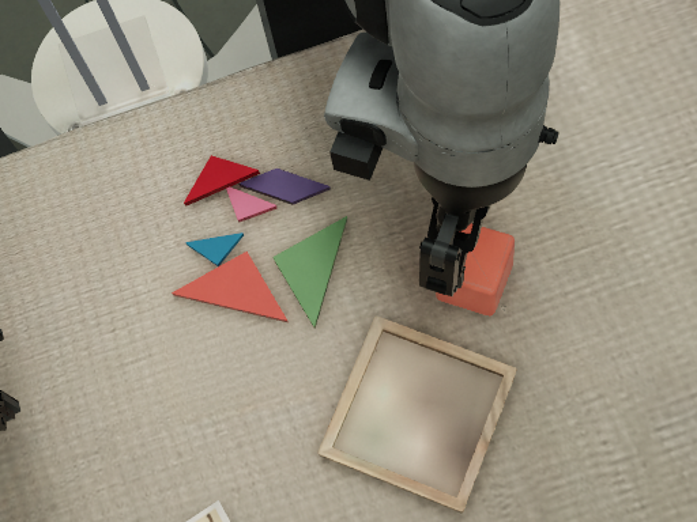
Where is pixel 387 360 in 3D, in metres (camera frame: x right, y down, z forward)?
(0.031, 0.080, 0.879)

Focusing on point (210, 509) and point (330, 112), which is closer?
point (330, 112)

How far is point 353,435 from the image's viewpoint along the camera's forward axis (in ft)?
2.819

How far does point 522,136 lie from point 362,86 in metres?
0.105

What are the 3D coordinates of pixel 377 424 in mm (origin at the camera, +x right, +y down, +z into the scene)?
(23, 129, 861)

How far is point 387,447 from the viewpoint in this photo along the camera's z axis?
33.61 inches

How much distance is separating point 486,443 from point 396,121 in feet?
1.016

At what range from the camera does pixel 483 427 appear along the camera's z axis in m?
0.848

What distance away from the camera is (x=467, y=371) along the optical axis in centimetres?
87.1

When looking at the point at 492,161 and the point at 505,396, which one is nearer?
the point at 492,161

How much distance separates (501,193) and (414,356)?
0.731 feet

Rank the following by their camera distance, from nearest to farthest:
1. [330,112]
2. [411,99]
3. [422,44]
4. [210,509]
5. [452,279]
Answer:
1. [422,44]
2. [411,99]
3. [330,112]
4. [452,279]
5. [210,509]

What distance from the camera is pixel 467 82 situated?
55.1 centimetres

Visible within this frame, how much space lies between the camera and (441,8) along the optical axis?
0.516 meters

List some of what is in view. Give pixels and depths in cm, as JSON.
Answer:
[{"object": "purple parallelogram", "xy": [274, 184], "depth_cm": 94.2}, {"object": "pink small triangle", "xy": [244, 205], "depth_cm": 93.7}, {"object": "green large triangle", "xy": [297, 268], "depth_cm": 91.2}, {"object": "dark red medium triangle", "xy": [211, 177], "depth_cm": 94.6}, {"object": "tangram puzzle tray", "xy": [395, 397], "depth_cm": 86.8}, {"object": "large red triangle", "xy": [245, 284], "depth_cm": 91.0}]

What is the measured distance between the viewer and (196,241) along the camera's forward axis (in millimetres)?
928

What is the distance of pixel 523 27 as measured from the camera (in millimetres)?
524

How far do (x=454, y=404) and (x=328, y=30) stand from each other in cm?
49.3
